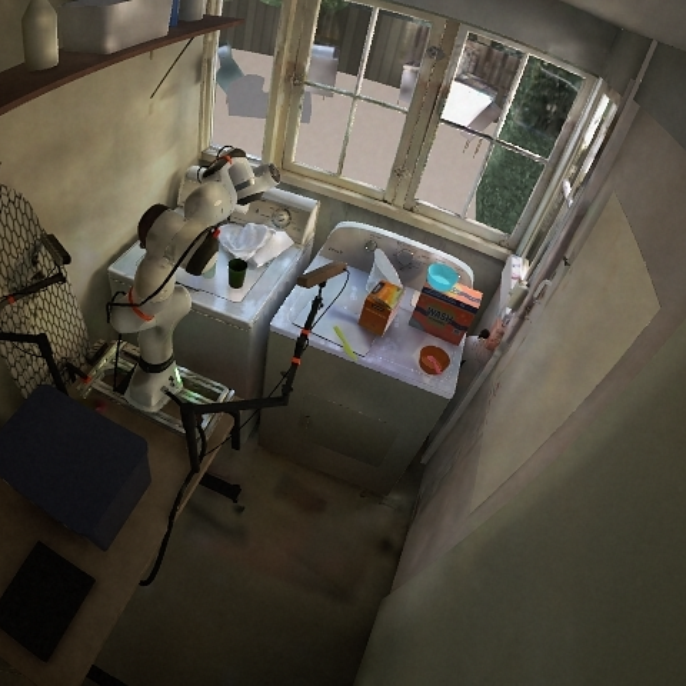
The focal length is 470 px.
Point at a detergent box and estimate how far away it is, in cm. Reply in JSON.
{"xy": [445, 307], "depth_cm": 173.3}
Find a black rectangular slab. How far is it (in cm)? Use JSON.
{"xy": [49, 583], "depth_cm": 102.3}
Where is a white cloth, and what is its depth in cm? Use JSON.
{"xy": [262, 245], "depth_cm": 193.6}
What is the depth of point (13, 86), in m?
0.832
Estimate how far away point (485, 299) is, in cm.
232.2
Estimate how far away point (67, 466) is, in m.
1.098
